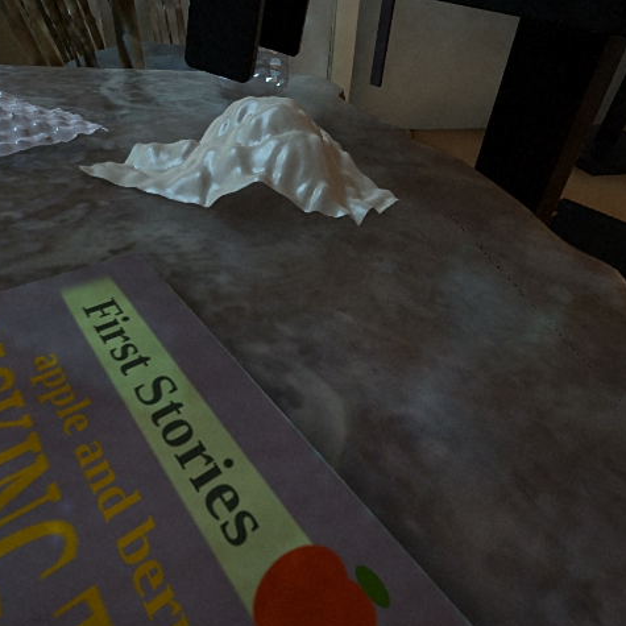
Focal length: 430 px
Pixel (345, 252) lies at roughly one hundred seventy-six millimetres from the camera.
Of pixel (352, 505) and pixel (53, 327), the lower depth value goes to pixel (352, 505).
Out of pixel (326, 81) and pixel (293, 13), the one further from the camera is pixel (326, 81).
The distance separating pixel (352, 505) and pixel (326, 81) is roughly four hundred twenty-four millimetres.
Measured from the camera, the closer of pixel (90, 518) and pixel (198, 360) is pixel (90, 518).
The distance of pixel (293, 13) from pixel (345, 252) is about one hundred twenty-three millimetres.
